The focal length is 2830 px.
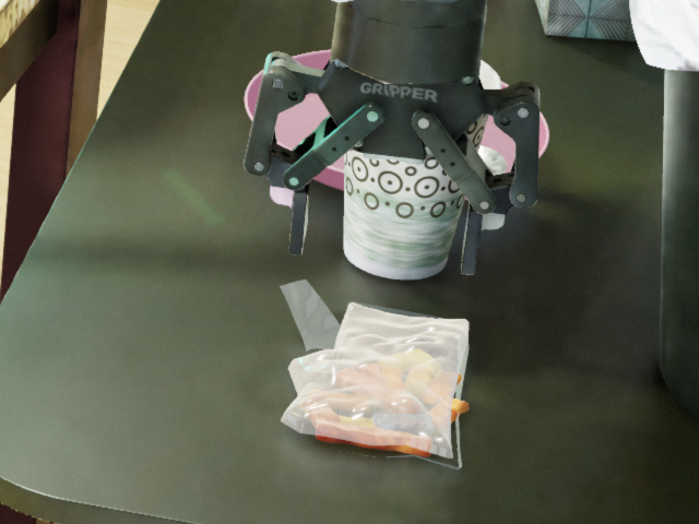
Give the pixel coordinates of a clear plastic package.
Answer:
(381, 377)

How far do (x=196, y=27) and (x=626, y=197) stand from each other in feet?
1.066

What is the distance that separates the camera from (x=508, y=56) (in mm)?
1877

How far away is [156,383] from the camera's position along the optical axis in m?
1.455

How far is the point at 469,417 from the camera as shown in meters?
1.463

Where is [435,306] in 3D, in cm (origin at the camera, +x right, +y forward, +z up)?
(4.7, 156.3, -2.4)

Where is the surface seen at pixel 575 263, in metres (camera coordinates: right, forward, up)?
(0.130, 1.628, -0.001)

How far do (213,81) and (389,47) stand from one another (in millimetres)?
411

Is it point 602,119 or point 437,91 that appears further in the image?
point 602,119

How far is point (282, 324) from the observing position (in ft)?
5.000

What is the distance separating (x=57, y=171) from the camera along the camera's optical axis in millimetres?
2012

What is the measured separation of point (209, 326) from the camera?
1.512 meters

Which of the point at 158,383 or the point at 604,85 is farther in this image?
the point at 604,85

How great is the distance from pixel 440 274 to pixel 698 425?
190 millimetres

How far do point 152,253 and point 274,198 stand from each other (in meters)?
0.138

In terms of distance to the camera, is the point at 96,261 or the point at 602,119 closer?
the point at 96,261

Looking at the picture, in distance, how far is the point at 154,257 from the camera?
1.573 meters

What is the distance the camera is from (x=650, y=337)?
1.561 m
